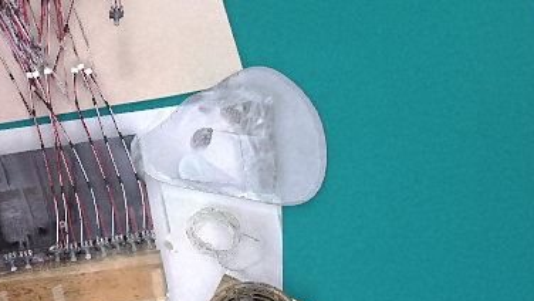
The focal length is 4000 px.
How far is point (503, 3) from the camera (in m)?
4.60
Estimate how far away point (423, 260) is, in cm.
452.8
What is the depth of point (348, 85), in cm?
457.0
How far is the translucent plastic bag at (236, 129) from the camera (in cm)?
454.3
